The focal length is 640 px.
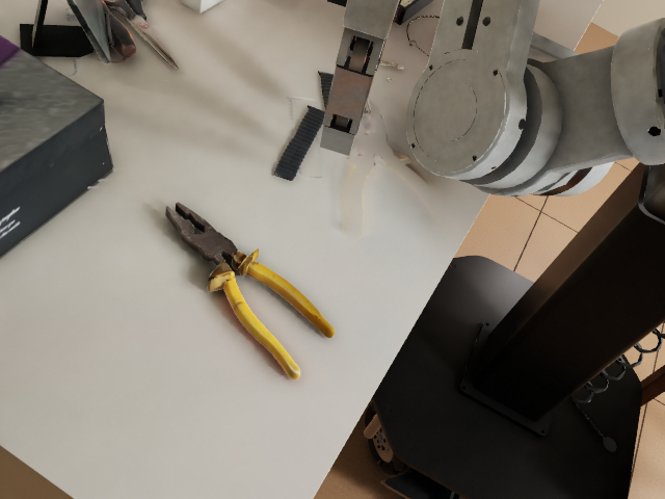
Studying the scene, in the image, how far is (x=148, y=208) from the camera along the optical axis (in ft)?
2.137

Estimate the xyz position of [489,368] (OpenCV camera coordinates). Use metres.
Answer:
(0.278, 0.210, 1.128)

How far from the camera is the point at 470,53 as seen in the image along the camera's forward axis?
40.5cm

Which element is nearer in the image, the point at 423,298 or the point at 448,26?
the point at 448,26

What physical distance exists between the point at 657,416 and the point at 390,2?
1.445 metres

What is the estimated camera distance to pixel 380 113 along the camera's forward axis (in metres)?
0.833

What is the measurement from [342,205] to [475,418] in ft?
2.025

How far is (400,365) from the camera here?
1187 mm

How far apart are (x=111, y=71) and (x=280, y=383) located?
43.7cm

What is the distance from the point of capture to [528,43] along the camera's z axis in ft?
1.295

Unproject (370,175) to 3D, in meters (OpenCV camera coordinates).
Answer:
(0.045, -0.088, 0.759)

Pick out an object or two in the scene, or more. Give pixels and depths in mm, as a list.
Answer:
- long black watch strap (308, 125): 779 mm
- black gift box (94, 159): 634 mm
- dark grey tablet (90, 15): 707 mm
- yellow handled pliers (211, 240): 623 mm

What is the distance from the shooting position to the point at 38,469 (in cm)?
48.2

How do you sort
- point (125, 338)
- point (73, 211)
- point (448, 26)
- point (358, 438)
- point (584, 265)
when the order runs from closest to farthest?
point (448, 26)
point (125, 338)
point (73, 211)
point (584, 265)
point (358, 438)

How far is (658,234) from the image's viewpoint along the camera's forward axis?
79.9 centimetres

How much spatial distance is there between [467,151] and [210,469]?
1.047 ft

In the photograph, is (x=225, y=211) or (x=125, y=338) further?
(x=225, y=211)

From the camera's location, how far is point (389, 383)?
1.159m
